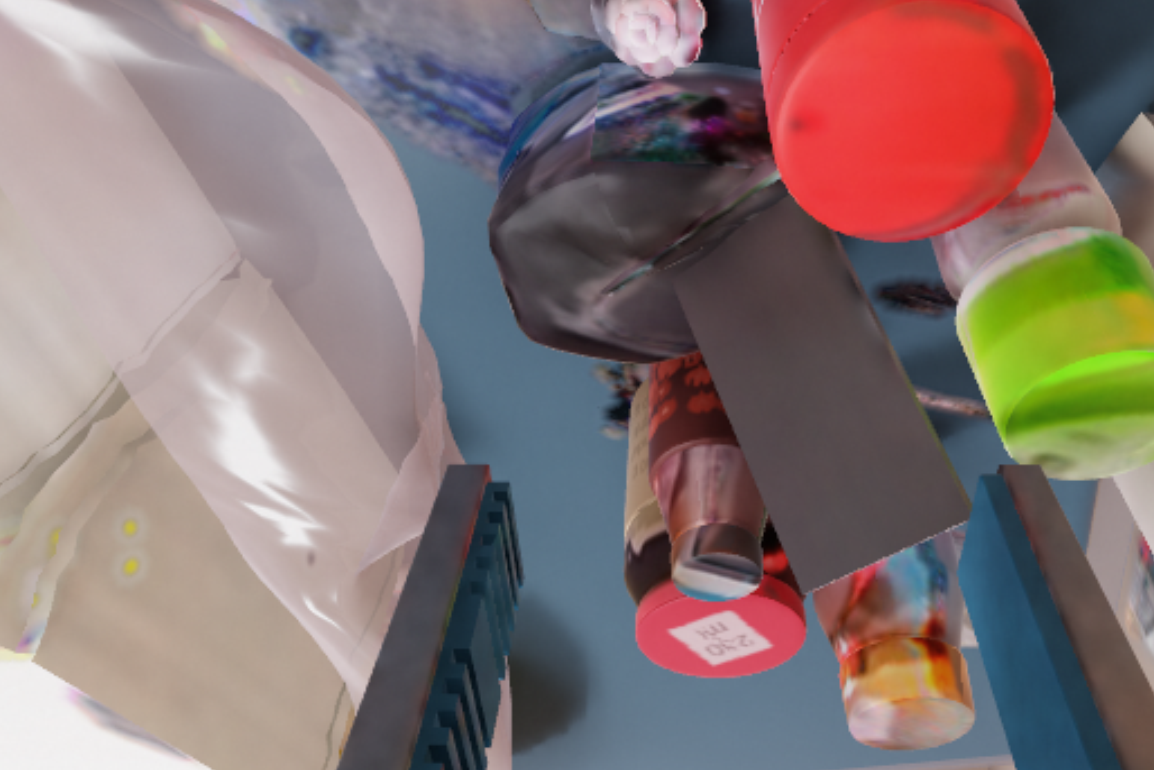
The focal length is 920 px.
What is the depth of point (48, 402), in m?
0.218
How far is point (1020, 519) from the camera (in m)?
0.123
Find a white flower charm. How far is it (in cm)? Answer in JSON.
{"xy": [638, 34], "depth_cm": 21.3}
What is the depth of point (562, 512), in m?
0.377
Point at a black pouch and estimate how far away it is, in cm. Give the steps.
Location: (724, 268)
Edges: (578, 74), (827, 585)
Size in pixels = √((827 - 578)² + (585 - 74)²) = 568 px
Real size ≈ 13.9 cm
Distance from the camera = focal length · real size / size in pixels = 920 · 13.9 / 568 = 22.5 cm
